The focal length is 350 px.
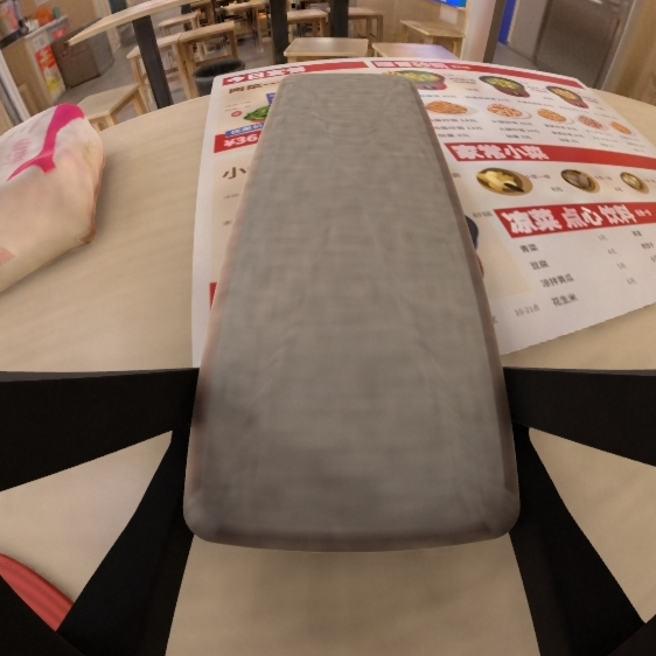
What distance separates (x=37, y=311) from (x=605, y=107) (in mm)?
517

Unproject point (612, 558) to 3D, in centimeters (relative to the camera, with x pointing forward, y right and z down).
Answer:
(7.5, 10.0, 8.5)

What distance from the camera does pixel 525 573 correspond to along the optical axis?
0.044 metres

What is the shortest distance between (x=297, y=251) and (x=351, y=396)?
3.3 cm

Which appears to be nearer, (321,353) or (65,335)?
(321,353)

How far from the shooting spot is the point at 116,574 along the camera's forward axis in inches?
1.54

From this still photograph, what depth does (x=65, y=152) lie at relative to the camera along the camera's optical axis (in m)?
0.128

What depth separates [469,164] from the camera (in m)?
0.169

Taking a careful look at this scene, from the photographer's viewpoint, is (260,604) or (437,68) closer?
(260,604)

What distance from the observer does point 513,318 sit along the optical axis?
0.398 ft

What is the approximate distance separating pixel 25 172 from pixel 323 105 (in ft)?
0.446

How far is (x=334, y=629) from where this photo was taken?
76 millimetres

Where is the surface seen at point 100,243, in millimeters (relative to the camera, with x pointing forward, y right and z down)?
(150, -118, -42)

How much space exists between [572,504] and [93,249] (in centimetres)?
23.5

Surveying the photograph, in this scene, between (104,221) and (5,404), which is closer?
(5,404)

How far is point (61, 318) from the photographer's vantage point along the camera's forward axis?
5.09 inches

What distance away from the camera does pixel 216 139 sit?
18.6 centimetres
